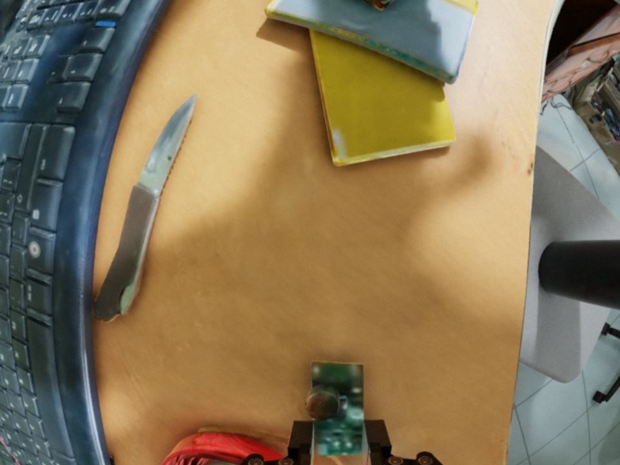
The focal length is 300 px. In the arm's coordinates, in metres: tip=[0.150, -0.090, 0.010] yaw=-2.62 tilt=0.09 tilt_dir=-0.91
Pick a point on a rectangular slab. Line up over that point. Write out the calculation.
Rectangular slab: pixel (434, 37)
Spot straight below the gripper: (337, 408)
Offset right in the picture ≈ 0.045 m
Offset up in the picture ≈ 0.174 m
Picture right, in the arm's axes = (cos(yaw), sin(yaw)) = (cos(-2.62), sin(-2.62)) = (-0.867, -0.498)
Picture up, in the arm's axes = (-sin(yaw), cos(yaw)) = (0.498, -0.867)
Move = offset right × picture right + offset up × picture up = 0.045 × (-0.867, -0.498) + 0.174 × (0.498, -0.867) = (0.048, -0.173) m
Goal = tip + move = (0.150, -0.090) + (0.048, -0.173) = (0.198, -0.263) m
Distance to move = √(0.048² + (-0.173)²) = 0.180 m
Already lined up (within 0.02 m)? 0.180 ≥ 0.02, so no
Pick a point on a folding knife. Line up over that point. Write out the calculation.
Folding knife: pixel (172, 133)
Spot straight below the gripper: (337, 408)
Offset right in the picture ≈ -0.081 m
Offset up in the picture ≈ 0.132 m
Picture right, in the arm's axes = (cos(yaw), sin(yaw)) = (cos(-2.62), sin(-2.62)) = (-0.867, -0.498)
Picture up, in the arm's axes = (-sin(yaw), cos(yaw)) = (0.498, -0.867)
Move = offset right × picture right + offset up × picture up = -0.081 × (-0.867, -0.498) + 0.132 × (0.498, -0.867) = (0.136, -0.074) m
Goal = tip + move = (0.150, -0.090) + (0.136, -0.074) = (0.286, -0.164) m
Distance to move = √(0.136² + (-0.074)²) = 0.155 m
Already lined up (within 0.02 m)? 0.155 ≥ 0.02, so no
